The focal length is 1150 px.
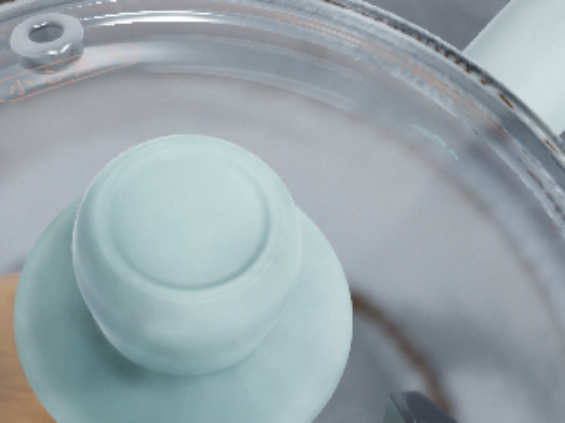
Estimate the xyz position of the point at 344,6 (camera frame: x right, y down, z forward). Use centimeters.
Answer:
(1.2, -3.9, 21.7)

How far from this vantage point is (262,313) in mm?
144

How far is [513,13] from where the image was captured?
25.7cm

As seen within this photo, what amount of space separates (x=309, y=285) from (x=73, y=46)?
64 millimetres

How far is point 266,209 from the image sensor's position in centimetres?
14.7

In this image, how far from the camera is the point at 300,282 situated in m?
0.168

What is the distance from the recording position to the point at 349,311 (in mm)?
170

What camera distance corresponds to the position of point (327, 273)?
17.2cm

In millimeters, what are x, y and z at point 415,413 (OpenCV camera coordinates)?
(14, 21, 118)

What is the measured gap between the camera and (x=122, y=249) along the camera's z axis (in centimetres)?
14.2

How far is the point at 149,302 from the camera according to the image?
139mm

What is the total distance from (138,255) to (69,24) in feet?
0.240

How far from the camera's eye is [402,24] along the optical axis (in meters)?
0.215

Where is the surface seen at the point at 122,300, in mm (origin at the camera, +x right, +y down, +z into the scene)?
(-20, 11, 140)
